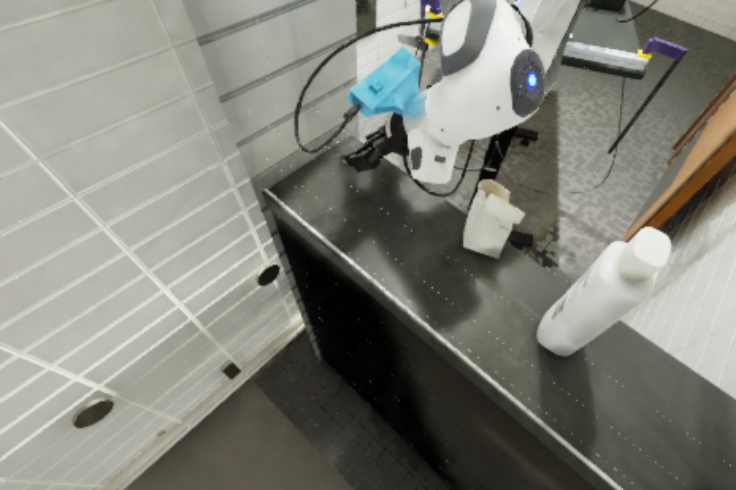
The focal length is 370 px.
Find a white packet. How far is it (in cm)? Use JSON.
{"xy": [489, 241], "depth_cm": 58.3}
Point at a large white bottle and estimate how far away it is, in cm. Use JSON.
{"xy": [597, 306], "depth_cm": 41.2}
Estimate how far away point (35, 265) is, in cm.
58.3
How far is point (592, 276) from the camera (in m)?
0.41
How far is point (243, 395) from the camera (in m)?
1.41
